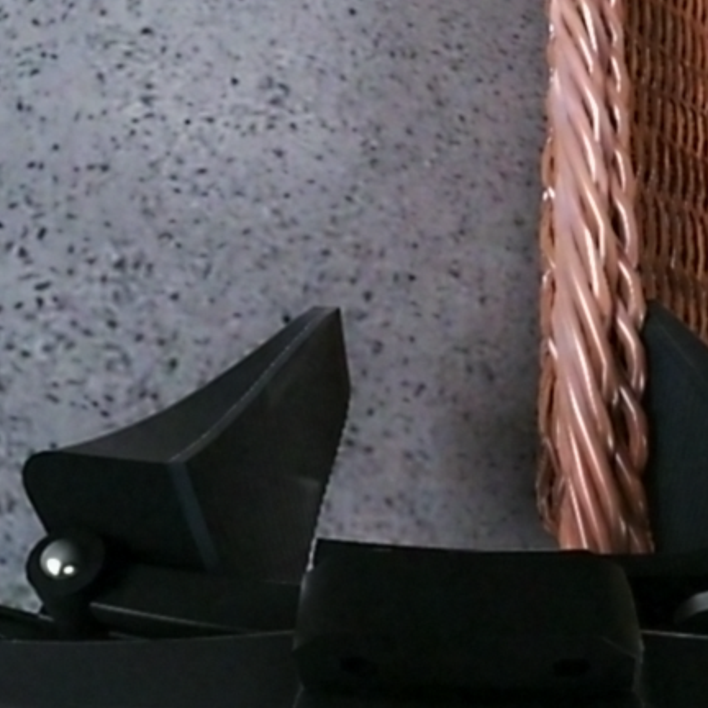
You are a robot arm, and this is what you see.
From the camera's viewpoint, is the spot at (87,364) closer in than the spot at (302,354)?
No
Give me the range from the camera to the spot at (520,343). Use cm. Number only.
17.7
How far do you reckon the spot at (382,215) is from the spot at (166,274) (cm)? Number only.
5.7
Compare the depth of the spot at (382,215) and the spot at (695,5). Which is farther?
spot at (695,5)
